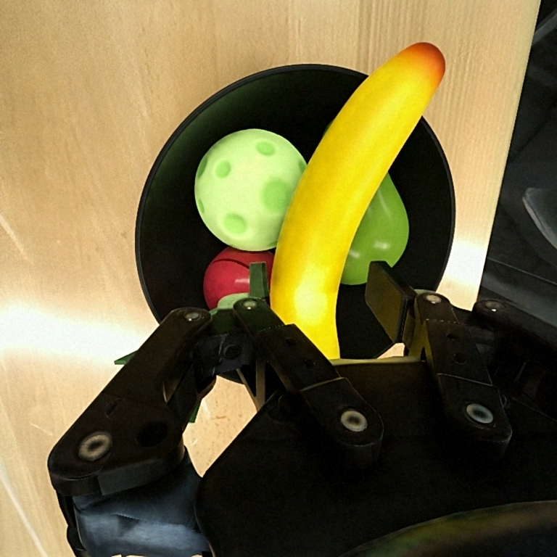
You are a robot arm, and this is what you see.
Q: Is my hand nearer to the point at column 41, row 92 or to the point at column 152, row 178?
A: The point at column 152, row 178
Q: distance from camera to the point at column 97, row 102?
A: 7.5 in
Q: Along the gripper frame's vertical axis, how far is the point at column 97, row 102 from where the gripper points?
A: Up: 3.1 in
